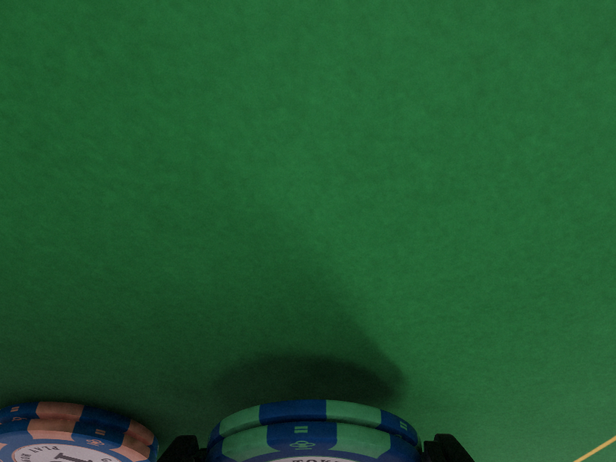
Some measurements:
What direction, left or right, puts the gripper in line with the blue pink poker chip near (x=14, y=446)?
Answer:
left
